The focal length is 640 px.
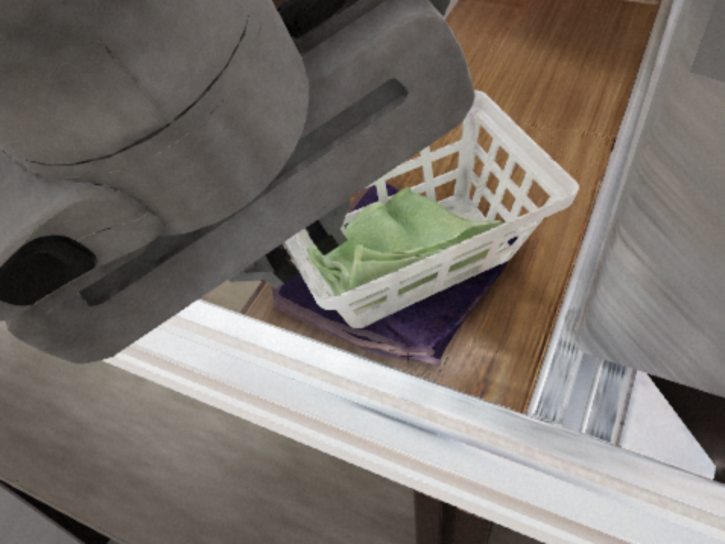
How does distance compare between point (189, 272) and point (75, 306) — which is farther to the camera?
point (189, 272)

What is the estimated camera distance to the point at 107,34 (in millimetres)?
135

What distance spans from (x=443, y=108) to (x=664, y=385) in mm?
198

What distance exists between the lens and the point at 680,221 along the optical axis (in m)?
0.224

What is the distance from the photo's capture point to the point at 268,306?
0.387 m

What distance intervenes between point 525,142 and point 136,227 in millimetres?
236

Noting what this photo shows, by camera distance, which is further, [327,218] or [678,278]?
[327,218]

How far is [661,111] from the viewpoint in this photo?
0.197 metres

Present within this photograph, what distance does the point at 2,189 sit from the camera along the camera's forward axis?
18.4cm

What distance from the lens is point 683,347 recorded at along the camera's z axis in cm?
27.3

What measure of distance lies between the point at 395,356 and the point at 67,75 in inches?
9.80

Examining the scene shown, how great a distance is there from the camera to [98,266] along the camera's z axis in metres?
0.202

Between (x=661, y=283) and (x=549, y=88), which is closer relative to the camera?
(x=661, y=283)

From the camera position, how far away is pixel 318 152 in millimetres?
243

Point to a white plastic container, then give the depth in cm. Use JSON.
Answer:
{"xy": [464, 207], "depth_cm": 40.8}

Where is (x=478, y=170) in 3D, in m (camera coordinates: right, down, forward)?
(0.080, -0.070, 0.446)

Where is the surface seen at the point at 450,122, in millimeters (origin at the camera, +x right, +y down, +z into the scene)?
(37, -63, 268)

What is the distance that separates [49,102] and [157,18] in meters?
0.031
